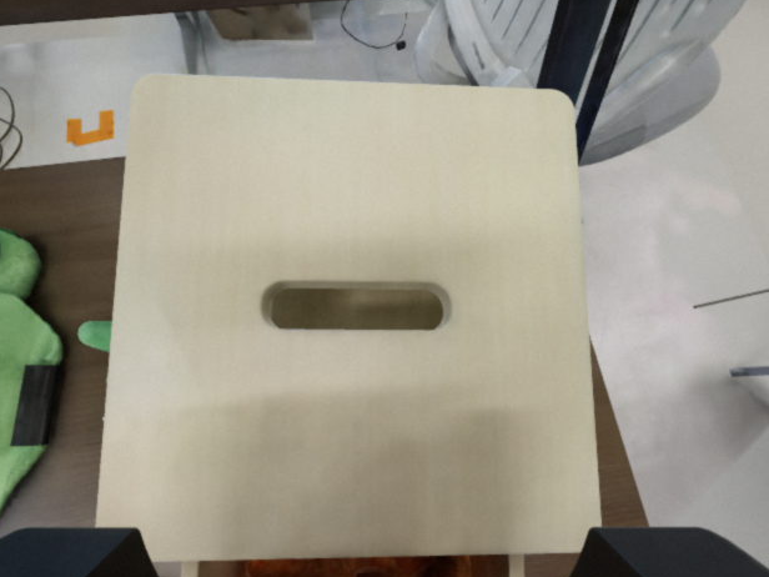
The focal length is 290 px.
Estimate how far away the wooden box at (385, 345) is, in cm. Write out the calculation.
Actual span ≈ 14.7 cm
Edges: (111, 335), (590, 354)
Apparent span = √((590 − 111)² + (354 − 335)²) = 479 px
Distance from the camera = focal length × actual span / apparent span = 290 × 14.7 / 479 = 8.9 cm
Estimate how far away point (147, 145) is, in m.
0.093
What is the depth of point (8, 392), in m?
0.184
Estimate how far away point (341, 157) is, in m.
0.095
